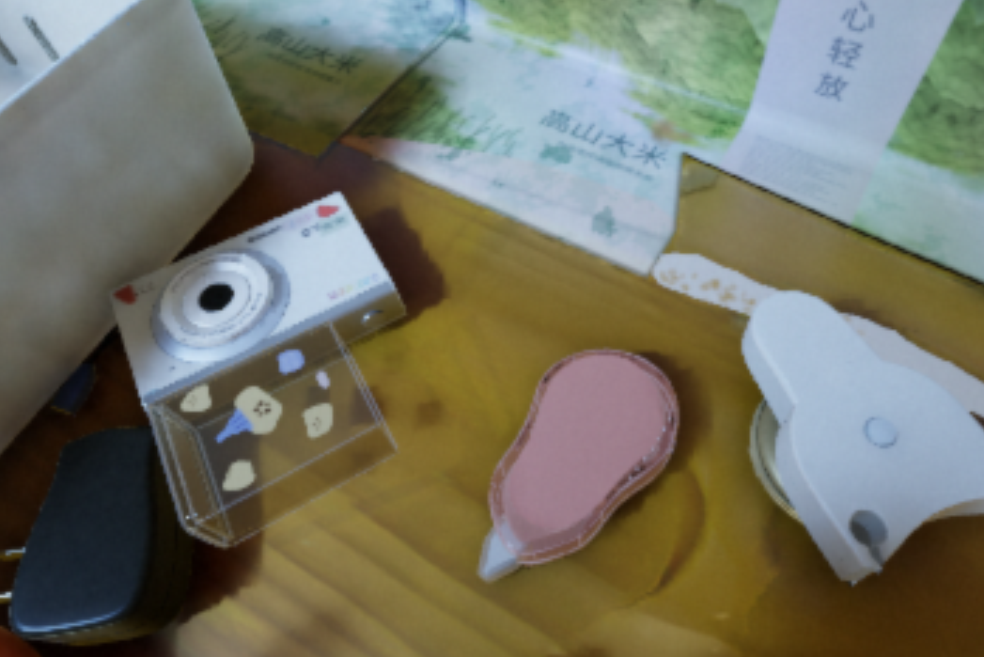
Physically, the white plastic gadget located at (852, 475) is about 0.07m in length.
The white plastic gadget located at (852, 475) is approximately 0.05m in width.
